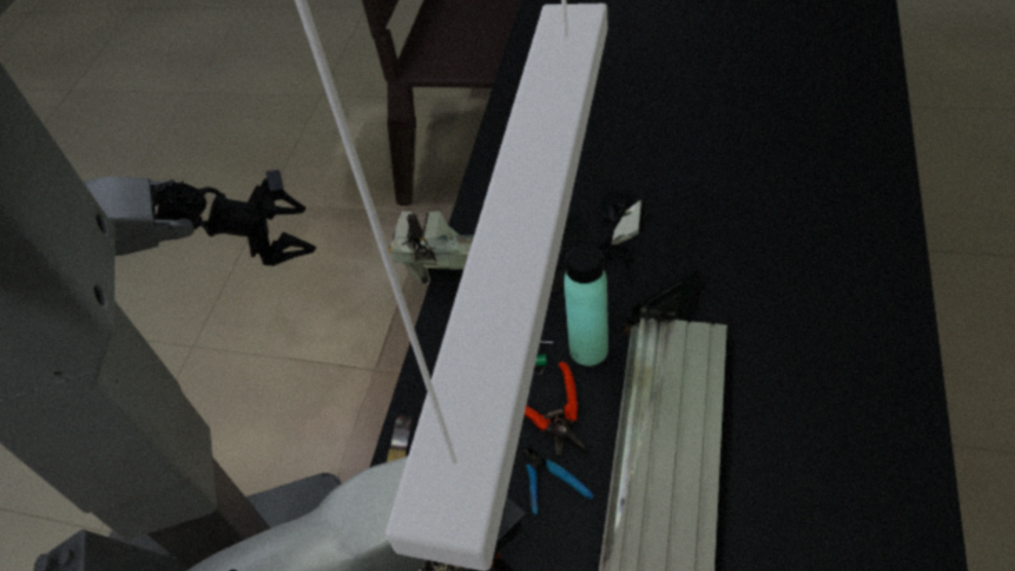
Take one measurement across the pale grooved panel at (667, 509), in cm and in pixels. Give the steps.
Actual span ~ 14.3 cm
Opposite edges: (607, 503), (717, 514)
Apparent span = sqrt((717 - 607)**2 + (514 - 503)**2) = 111 px
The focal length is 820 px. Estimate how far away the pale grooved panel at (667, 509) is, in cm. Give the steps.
Depth = focal length * actual span / apparent span = 820 * 14.3 / 111 = 105.6 cm
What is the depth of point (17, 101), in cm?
85.3
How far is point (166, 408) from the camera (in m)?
1.197
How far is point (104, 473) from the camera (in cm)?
111.5
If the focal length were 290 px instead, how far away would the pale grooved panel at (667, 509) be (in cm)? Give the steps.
Depth = focal length * actual span / apparent span = 290 * 14.3 / 111 = 37.4 cm
